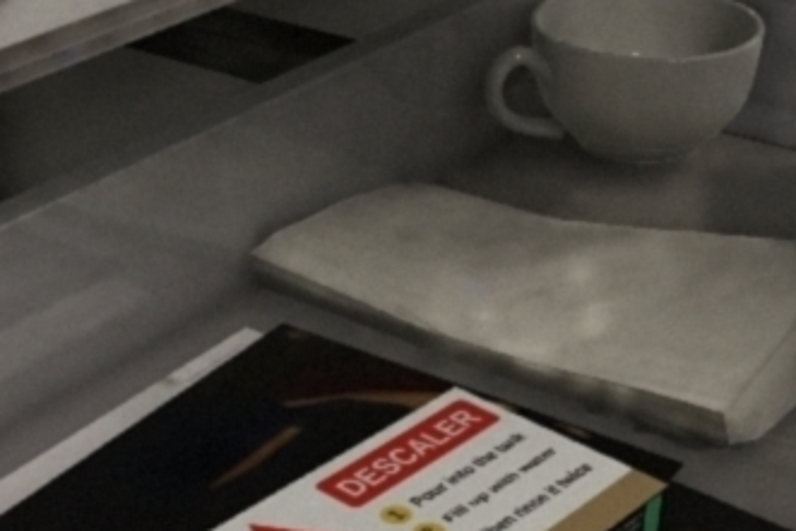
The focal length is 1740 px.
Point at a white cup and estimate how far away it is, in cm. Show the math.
Location: (583, 54)
Edge pixels: (531, 44), (746, 98)
Apparent span = sqrt((746 - 531)^2 + (98 - 44)^2) = 222 px
Physical span ≈ 9.2 cm
Distance = focal length * physical span / apparent span = 1740 * 9.2 / 222 = 72.1 cm
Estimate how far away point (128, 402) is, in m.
0.565
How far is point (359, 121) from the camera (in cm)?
66.9
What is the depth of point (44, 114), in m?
1.108
